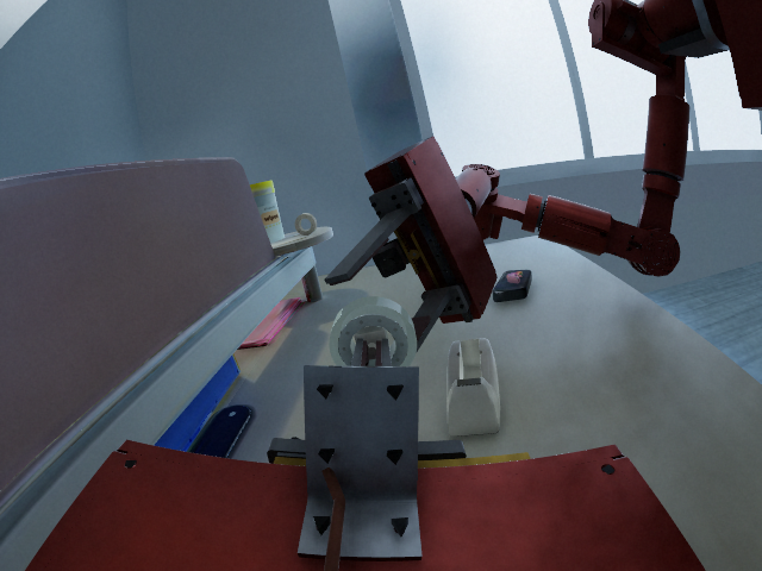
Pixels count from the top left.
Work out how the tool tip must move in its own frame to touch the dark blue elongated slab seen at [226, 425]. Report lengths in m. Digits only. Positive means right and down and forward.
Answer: [-0.182, 0.182, 0.144]
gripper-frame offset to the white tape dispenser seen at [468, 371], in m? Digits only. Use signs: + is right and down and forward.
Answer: [0.102, 0.111, 0.164]
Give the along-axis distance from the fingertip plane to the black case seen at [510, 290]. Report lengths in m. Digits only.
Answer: 0.358
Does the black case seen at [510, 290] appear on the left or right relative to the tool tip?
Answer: right
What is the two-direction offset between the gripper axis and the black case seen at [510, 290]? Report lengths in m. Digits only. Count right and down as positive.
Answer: [0.215, 0.080]
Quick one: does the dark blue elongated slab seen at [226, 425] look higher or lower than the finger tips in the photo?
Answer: lower
